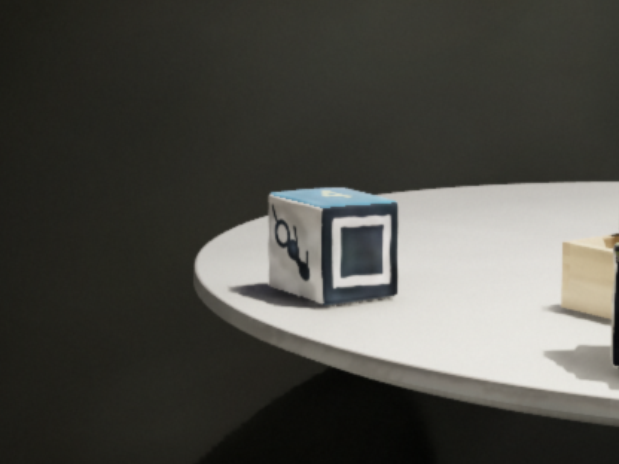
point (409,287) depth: 142 centimetres
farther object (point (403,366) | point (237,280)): Point (237,280)
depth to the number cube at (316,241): 133 centimetres
